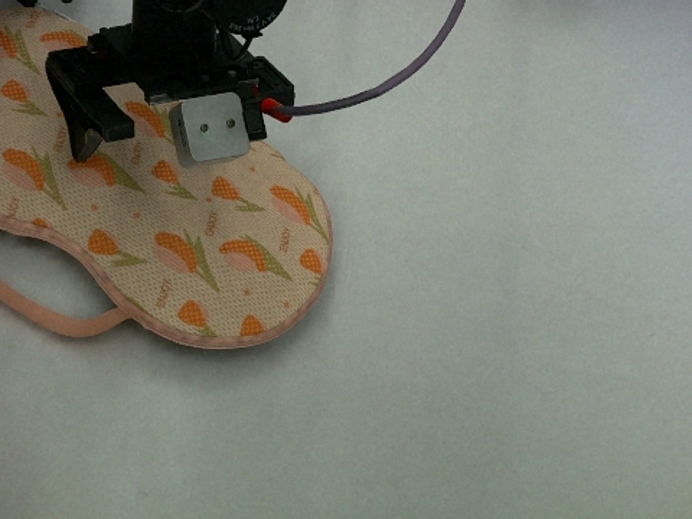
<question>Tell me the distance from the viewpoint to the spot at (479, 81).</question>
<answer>6.5 ft</answer>
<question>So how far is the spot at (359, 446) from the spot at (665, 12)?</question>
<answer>1.6 ft</answer>
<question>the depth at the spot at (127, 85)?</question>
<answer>6.0 ft</answer>
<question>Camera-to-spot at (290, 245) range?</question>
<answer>6.0 ft</answer>
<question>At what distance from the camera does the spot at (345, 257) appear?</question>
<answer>6.2 ft</answer>
